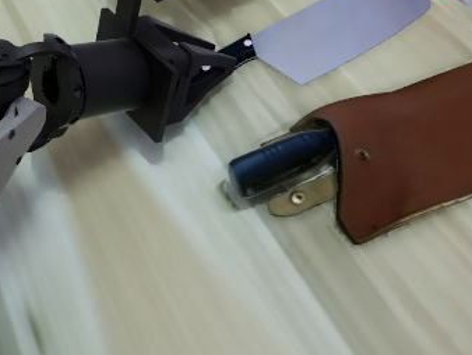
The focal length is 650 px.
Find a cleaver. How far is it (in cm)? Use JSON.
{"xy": [270, 160], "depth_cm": 48.2}
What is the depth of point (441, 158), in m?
0.500
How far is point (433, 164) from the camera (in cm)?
49.6
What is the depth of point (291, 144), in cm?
49.1
